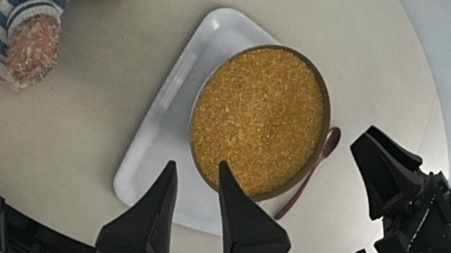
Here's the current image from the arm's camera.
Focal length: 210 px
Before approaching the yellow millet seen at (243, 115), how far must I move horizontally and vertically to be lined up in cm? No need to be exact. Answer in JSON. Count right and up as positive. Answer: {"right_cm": 4, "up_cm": 1}
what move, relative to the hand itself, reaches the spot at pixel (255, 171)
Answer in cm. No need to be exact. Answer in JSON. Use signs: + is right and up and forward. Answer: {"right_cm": 5, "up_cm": -5, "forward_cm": 4}
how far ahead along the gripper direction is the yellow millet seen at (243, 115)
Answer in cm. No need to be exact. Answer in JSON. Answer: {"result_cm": 6}
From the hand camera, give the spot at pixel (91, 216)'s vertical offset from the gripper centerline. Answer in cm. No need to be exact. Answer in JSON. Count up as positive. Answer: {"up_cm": -14}
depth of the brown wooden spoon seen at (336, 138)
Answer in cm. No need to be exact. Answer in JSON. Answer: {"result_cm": 30}
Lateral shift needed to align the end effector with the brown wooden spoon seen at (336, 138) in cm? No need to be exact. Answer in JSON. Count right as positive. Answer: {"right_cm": 22}
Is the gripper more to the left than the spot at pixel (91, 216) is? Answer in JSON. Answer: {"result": false}
